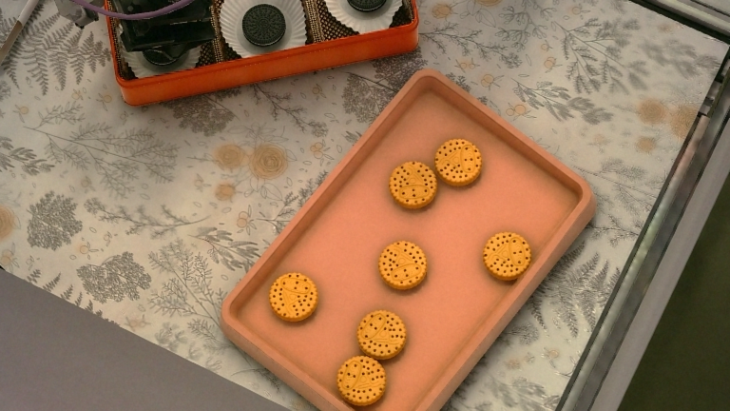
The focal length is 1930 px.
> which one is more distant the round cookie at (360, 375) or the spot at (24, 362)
the round cookie at (360, 375)
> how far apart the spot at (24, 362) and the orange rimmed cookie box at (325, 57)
0.85 m
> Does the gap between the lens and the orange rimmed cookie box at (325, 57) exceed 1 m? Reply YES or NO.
YES
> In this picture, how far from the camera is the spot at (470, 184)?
1.98 m
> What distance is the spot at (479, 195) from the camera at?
1.98 m
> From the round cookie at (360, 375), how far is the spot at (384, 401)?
0.04 m
